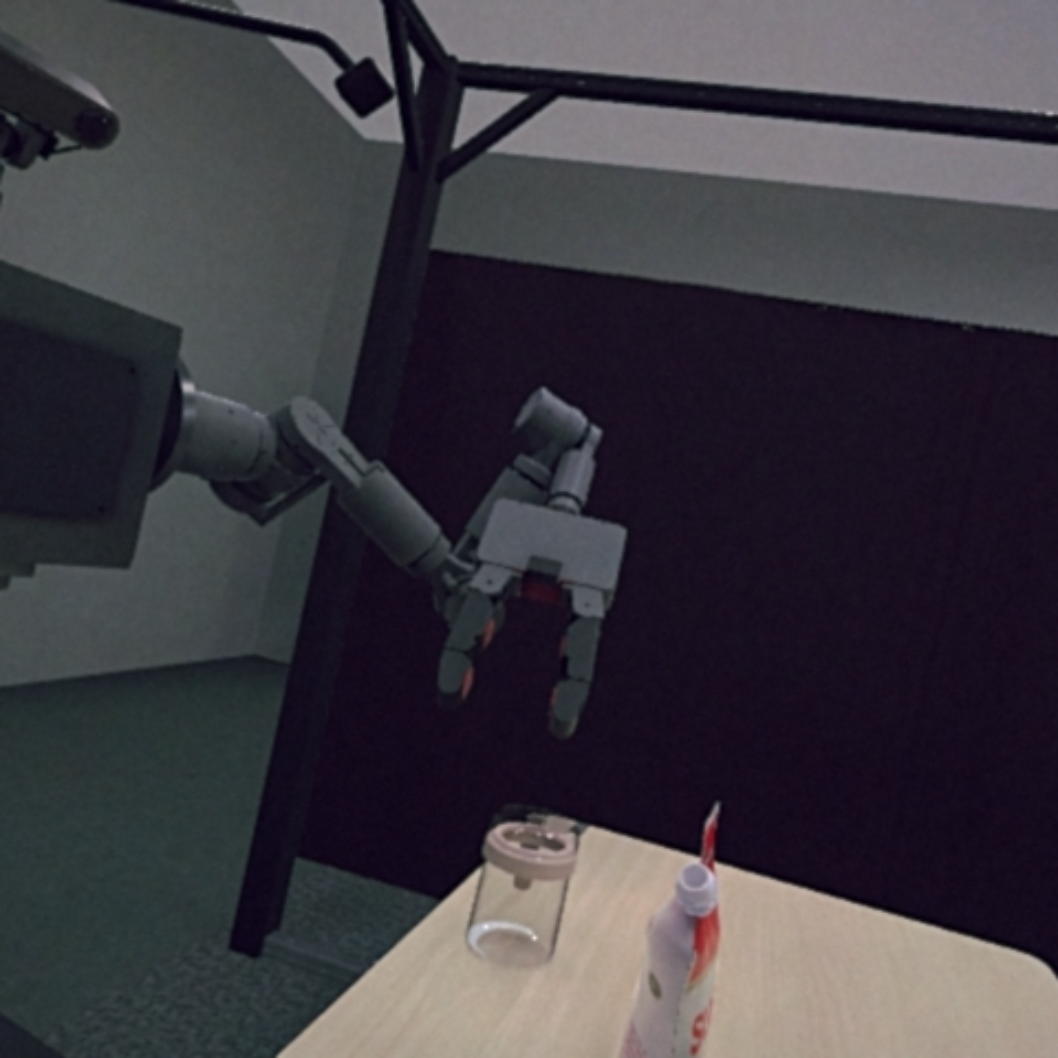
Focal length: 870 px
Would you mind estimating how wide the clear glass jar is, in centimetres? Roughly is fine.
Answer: 7
